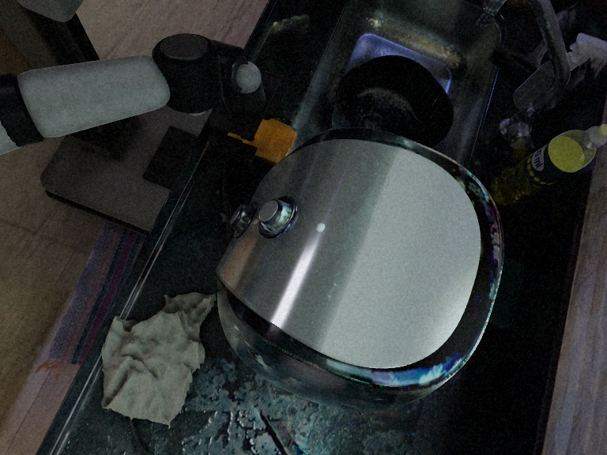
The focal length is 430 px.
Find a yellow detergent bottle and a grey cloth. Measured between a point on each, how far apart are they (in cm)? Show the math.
Yellow detergent bottle: at (554, 156), depth ≈ 58.8 cm
Grey cloth: at (137, 385), depth ≈ 56.2 cm
Gap across the image ≈ 63.5 cm
Depth gap = 58.8 − 56.2 = 2.6 cm
Distance = √(gap across the image² + depth gap²) = √(63.5² + 2.6²) = 63.6 cm
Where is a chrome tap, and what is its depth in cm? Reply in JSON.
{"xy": [510, 126], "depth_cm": 74.4}
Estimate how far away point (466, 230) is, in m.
0.37
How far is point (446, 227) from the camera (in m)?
0.37
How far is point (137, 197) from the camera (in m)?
1.33
